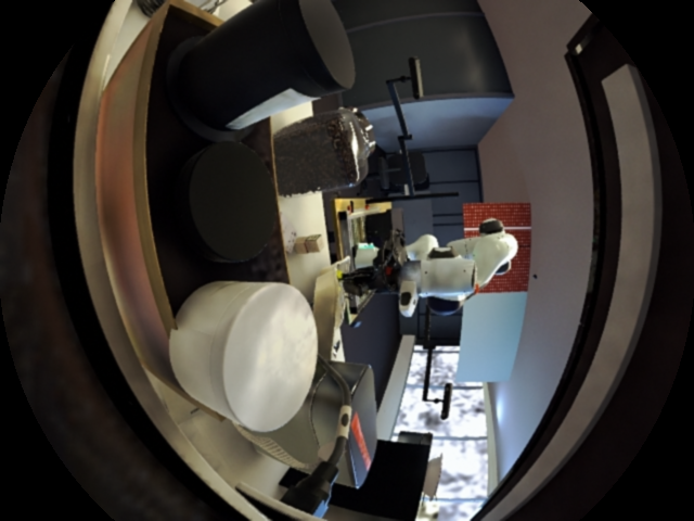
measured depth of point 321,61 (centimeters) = 7
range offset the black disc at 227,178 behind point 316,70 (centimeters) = 4
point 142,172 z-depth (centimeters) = 8
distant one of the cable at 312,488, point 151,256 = cable at 312,488
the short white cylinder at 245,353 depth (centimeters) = 9
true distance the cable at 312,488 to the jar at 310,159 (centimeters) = 44
